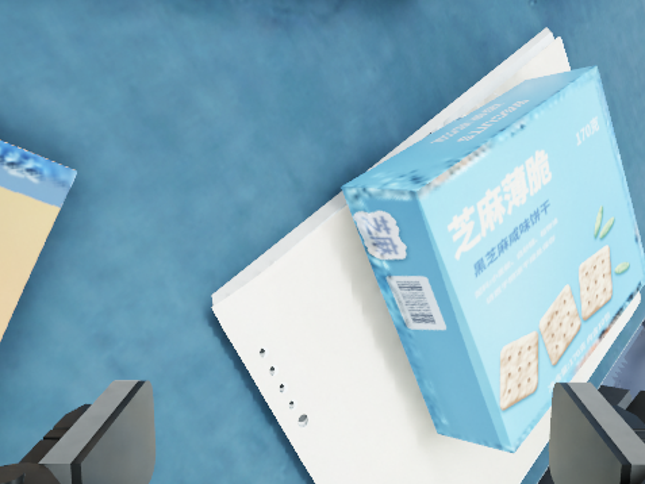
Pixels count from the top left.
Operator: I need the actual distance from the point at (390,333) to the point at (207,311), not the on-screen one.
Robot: approximately 97 mm
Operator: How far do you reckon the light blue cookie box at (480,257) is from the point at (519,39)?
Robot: approximately 177 mm
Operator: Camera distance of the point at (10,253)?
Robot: approximately 209 mm
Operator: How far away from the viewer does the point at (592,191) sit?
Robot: approximately 355 mm
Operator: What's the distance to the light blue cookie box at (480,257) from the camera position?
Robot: approximately 295 mm
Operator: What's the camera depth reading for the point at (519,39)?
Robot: approximately 403 mm
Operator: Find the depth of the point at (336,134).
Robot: approximately 313 mm
